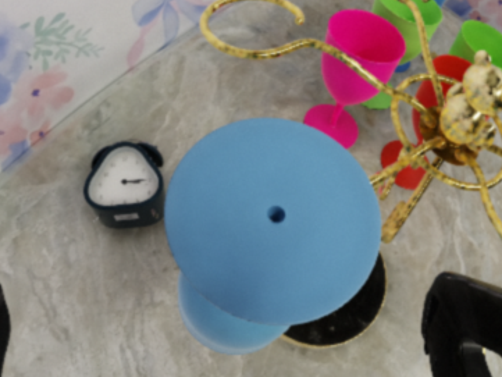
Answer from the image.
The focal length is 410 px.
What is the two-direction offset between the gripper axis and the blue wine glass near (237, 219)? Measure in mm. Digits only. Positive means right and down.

+8, +11

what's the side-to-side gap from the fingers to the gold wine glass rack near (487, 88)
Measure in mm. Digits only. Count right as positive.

+109

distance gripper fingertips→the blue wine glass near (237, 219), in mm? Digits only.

62

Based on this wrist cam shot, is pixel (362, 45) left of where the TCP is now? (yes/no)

No

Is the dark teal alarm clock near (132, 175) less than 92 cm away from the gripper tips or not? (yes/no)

Yes

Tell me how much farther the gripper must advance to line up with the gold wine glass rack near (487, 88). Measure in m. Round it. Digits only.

0.08

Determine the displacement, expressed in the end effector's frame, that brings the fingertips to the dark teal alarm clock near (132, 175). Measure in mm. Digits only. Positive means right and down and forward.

-77, +103, +355

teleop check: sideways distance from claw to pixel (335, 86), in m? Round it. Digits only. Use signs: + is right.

+0.14

